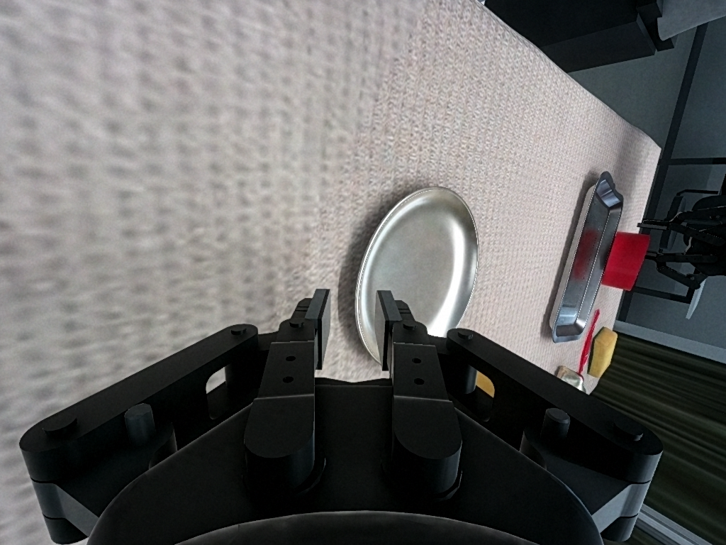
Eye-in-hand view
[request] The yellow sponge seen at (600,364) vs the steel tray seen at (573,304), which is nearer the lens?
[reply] the steel tray
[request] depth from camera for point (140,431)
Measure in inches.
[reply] about 2.7 inches
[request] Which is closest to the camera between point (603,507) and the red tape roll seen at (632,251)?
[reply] point (603,507)
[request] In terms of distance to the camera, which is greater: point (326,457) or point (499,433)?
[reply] point (499,433)
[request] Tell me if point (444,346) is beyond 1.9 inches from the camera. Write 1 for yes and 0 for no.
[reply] 1
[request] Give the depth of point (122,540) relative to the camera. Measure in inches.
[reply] about 1.8 inches
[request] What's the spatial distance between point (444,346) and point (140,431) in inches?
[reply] about 3.5 inches
